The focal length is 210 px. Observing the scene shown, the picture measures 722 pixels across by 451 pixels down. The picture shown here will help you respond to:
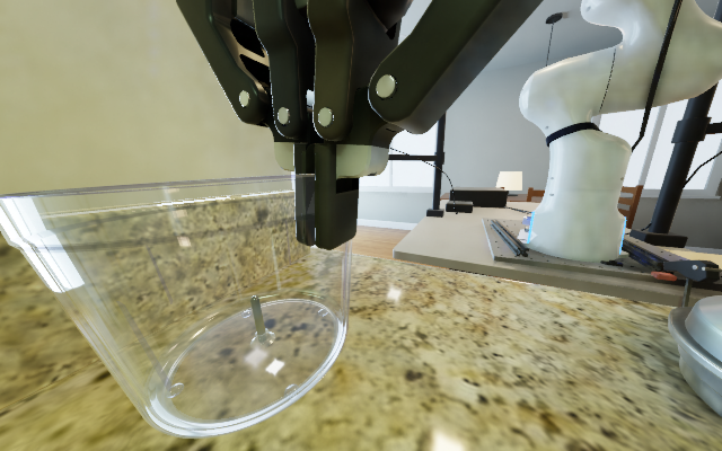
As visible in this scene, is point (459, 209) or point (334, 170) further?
point (459, 209)

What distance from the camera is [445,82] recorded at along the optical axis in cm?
5.1

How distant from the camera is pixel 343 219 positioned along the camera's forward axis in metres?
0.082

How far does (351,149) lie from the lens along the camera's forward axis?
0.066 meters

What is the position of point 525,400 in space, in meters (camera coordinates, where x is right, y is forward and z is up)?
(0.091, 0.118, -0.097)

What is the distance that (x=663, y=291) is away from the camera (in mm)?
337

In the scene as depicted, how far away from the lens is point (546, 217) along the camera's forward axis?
18.08 inches

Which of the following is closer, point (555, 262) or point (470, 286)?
point (470, 286)

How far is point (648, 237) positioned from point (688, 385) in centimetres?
67.8

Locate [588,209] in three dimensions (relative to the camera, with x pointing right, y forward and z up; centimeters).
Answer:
(43.4, 40.7, 3.1)

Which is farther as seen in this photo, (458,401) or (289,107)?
(458,401)

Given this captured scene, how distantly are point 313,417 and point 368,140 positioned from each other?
13.7 cm

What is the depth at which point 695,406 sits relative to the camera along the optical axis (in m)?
0.113

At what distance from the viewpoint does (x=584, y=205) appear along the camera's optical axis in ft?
1.341

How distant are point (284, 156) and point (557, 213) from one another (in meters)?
0.566

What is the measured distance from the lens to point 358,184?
0.089m

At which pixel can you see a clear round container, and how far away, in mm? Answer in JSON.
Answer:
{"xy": [241, 335], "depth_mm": 72}

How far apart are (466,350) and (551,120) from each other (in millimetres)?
508
